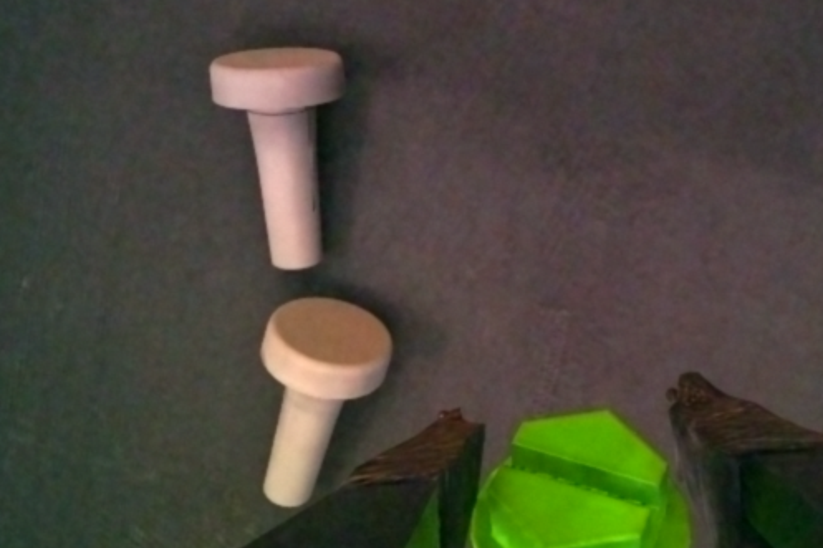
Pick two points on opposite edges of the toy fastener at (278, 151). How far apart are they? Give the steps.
True size ~ 5.8 cm
Edge pixels: (278, 48), (278, 267)
Size in the image = 267 - 48 = 219 px
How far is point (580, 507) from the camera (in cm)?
13.6
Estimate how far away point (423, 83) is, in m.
0.252
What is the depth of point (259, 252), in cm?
26.7
